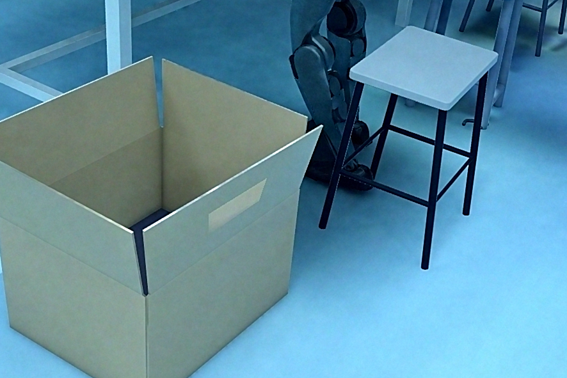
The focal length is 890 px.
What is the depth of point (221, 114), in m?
1.86
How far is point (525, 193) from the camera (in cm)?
251.4
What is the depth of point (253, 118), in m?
1.82
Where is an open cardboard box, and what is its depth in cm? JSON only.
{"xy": [207, 160], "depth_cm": 195.3}
